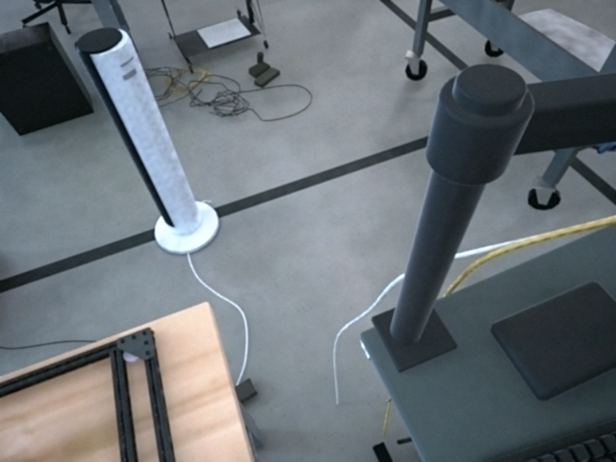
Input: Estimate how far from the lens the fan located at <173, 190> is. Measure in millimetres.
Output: 1656 millimetres
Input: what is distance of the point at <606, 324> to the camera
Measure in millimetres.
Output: 543 millimetres
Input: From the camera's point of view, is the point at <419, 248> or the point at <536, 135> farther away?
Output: the point at <419, 248>
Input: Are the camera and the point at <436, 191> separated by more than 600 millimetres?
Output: no
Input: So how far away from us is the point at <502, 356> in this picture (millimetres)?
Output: 551 millimetres
